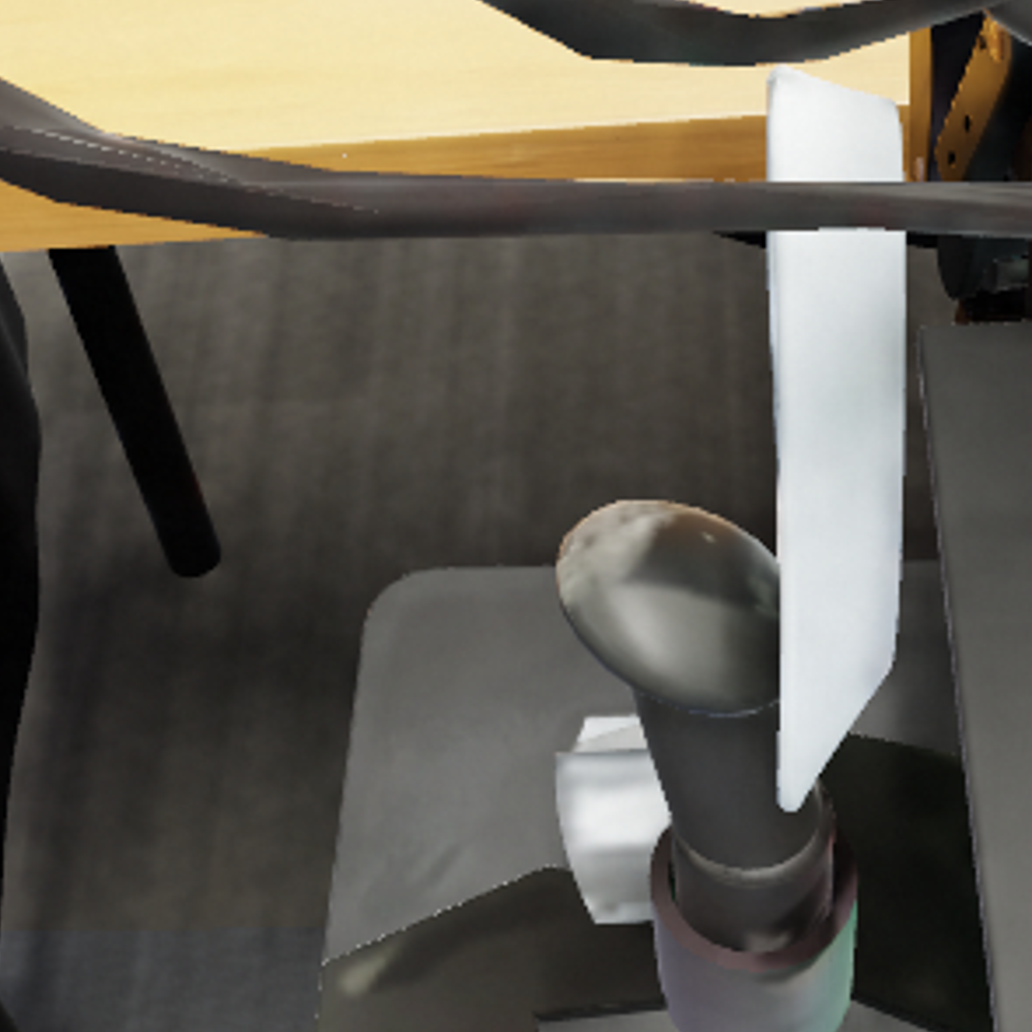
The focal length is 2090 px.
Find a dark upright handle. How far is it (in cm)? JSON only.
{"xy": [687, 631], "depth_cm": 27.5}
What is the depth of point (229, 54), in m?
0.490
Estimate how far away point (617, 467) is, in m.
1.504
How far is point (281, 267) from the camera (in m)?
1.675
